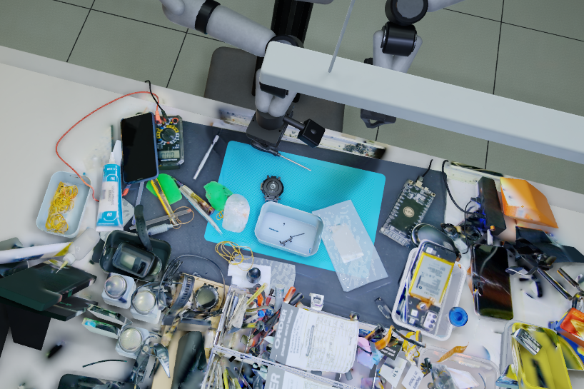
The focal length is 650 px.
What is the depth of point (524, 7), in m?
2.59
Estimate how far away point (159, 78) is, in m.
2.40
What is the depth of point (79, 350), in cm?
125.2
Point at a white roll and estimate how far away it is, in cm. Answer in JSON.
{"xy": [1, 255], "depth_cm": 128.0}
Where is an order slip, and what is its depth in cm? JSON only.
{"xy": [313, 346], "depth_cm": 120.5}
